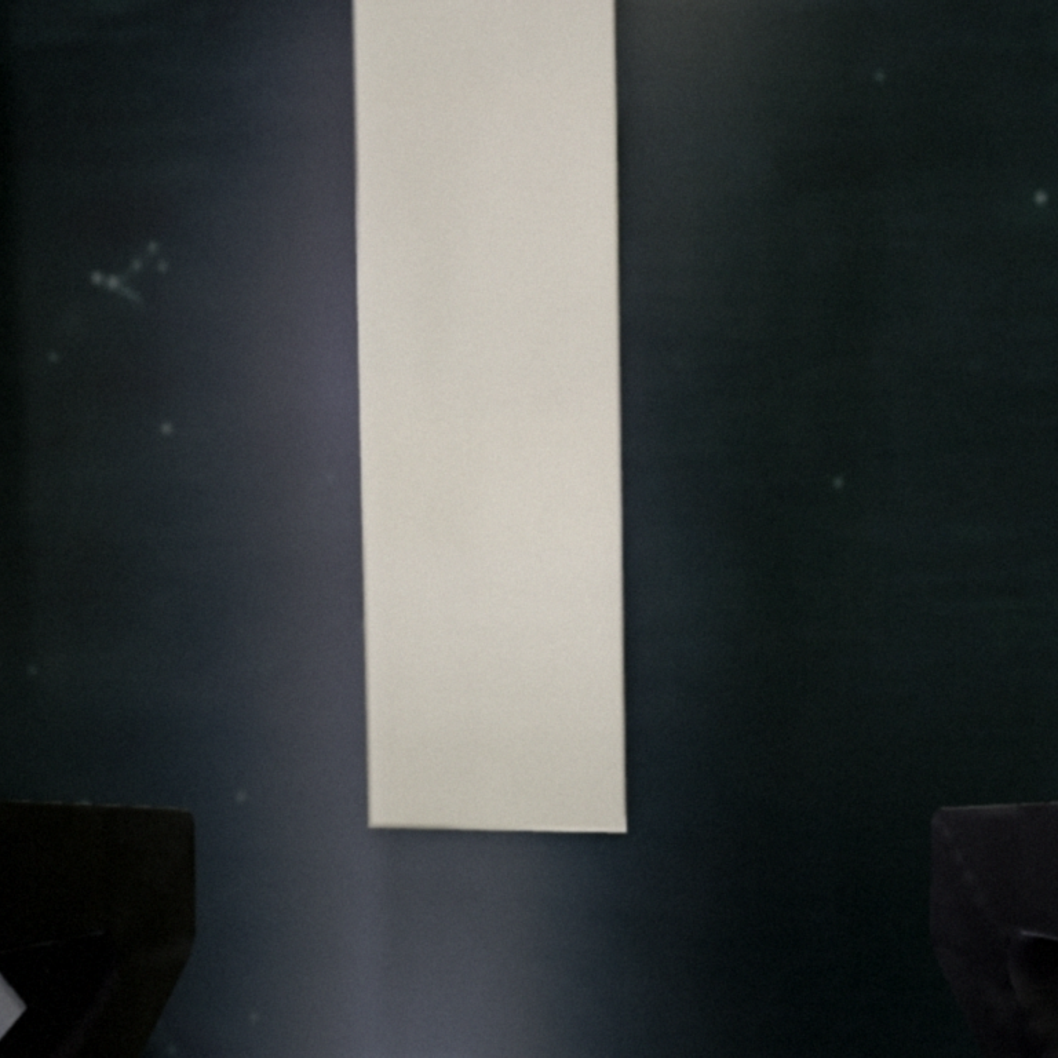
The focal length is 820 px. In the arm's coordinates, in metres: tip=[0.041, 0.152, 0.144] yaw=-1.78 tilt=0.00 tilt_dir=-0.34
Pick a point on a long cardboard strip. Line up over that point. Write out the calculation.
Long cardboard strip: at (528, 106)
Going straight down, the gripper lands at: (566, 699)
Gap right in the image ≈ -0.007 m
Gap up in the image ≈ 0.117 m
Image right, in the arm's axes = (cos(yaw), sin(yaw)) = (cos(-1.78), sin(-1.78)) = (-0.208, -0.978)
Image up, in the arm's axes = (-sin(yaw), cos(yaw)) = (0.978, -0.208)
Move = gap right × image right + gap up × image up = -0.007 × (-0.208, -0.978) + 0.117 × (0.978, -0.208) = (0.116, -0.017) m
New position = tip + move = (0.041, 0.152) + (0.116, -0.017) = (0.157, 0.135) m
Length of the move = √(0.116² + (-0.017)²) = 0.117 m
Lined up to begin with (within 0.02 m)? 0.117 ≥ 0.02, so no
